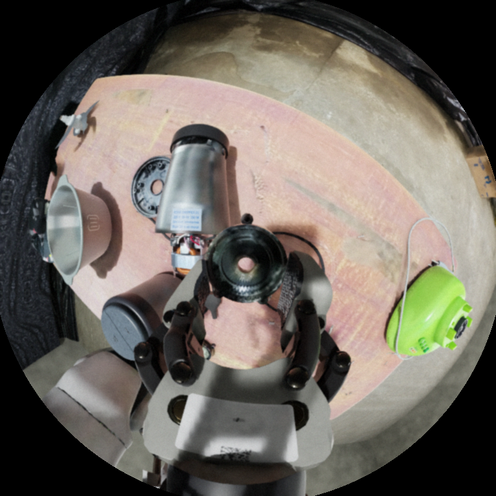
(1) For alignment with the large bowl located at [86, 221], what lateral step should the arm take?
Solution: 10.4 inches left
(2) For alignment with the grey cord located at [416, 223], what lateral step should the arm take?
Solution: 12.7 inches right
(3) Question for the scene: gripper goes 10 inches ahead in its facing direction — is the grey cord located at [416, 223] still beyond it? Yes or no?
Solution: no
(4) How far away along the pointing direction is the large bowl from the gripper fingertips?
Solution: approx. 3.3 inches
